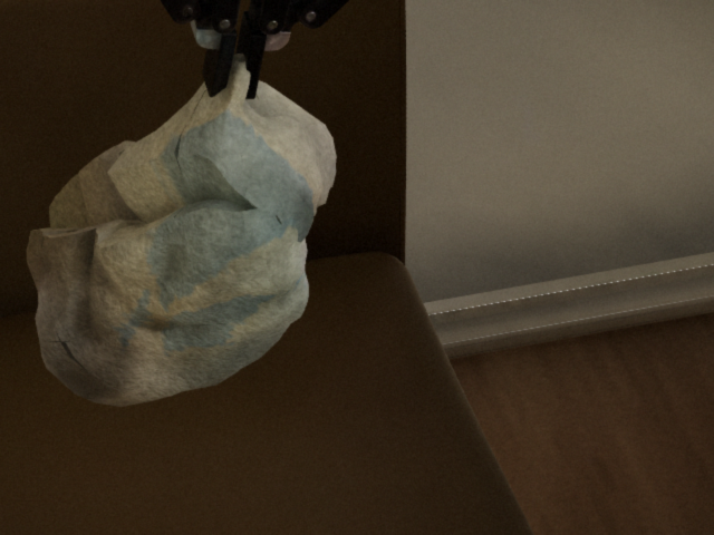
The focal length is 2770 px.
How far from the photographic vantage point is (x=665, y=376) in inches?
96.76

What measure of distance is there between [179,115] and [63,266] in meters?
0.093

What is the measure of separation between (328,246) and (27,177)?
8.64 inches

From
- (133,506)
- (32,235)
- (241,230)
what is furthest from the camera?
(133,506)

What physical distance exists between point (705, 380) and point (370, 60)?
0.779m

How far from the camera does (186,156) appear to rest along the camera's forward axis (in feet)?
4.210

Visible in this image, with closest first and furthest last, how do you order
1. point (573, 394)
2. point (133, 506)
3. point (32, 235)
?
point (32, 235) < point (133, 506) < point (573, 394)

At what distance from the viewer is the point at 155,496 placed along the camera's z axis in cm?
165.4

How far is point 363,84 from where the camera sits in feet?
5.846

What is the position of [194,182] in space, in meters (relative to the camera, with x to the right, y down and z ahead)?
(-0.075, -0.040, 1.288)

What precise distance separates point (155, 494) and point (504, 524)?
0.686ft

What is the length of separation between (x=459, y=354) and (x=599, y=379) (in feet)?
0.415

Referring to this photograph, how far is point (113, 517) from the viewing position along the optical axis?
164.0 centimetres

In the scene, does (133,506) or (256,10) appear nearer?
(256,10)

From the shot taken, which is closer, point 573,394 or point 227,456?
point 227,456

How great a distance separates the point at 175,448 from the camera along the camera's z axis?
66.43 inches

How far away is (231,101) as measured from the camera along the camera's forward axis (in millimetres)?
1285

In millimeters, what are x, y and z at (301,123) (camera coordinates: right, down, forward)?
(-26, -69, 1324)

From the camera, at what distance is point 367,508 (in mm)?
1651

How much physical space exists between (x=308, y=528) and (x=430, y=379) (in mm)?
165

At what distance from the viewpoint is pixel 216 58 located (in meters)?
1.281

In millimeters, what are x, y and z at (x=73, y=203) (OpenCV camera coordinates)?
(-141, -32, 1372)

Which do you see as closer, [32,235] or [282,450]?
[32,235]
